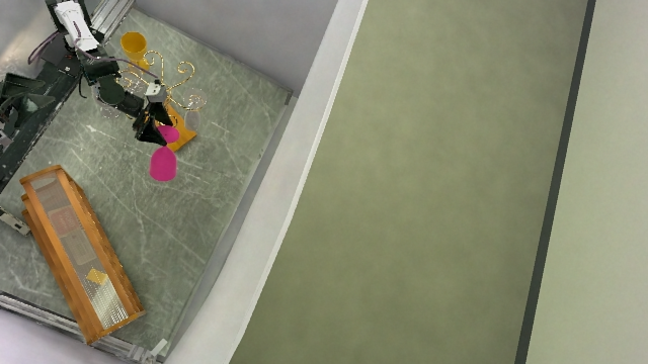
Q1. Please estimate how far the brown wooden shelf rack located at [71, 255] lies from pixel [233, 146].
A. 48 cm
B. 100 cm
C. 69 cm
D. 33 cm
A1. C

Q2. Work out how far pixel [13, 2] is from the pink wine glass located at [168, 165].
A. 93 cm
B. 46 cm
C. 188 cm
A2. A

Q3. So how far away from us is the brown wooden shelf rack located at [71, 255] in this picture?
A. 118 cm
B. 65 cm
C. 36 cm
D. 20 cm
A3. A

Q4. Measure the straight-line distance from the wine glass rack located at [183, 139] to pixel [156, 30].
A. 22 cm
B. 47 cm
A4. B

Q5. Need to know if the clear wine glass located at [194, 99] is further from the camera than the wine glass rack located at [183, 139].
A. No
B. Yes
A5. A

